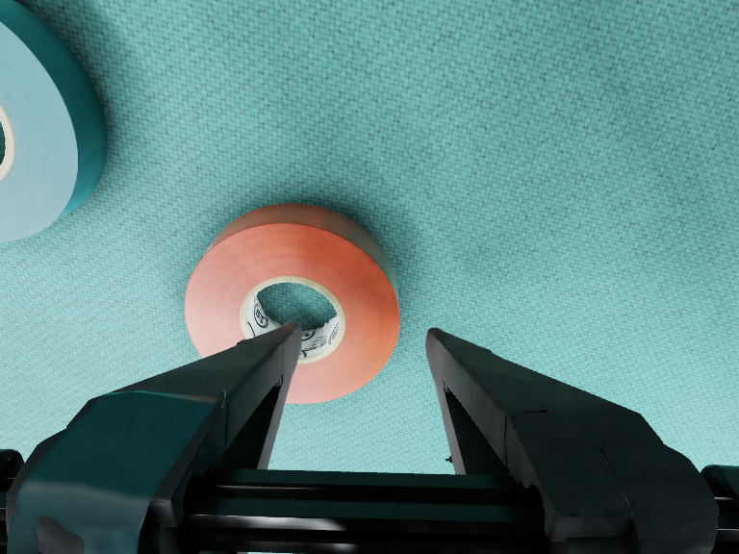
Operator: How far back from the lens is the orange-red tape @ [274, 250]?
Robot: 6.2 inches
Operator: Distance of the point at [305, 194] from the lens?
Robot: 6.7 inches
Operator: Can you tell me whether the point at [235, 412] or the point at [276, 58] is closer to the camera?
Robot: the point at [235, 412]
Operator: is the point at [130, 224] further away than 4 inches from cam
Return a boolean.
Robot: true
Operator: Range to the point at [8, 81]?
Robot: 5.3 inches
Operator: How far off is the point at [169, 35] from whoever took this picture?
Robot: 5.8 inches
